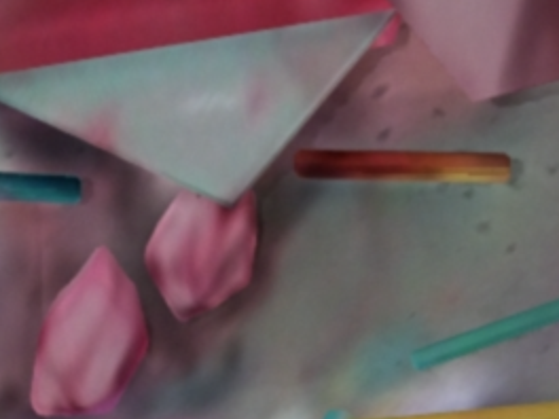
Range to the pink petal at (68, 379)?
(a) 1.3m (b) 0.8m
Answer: (a)
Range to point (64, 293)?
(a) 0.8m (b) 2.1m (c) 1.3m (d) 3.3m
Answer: (c)
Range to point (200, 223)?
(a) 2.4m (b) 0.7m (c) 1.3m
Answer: (c)
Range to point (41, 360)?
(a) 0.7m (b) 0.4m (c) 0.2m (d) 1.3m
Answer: (d)
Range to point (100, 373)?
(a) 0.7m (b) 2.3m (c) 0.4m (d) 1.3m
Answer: (d)
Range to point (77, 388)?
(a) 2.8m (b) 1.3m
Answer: (b)
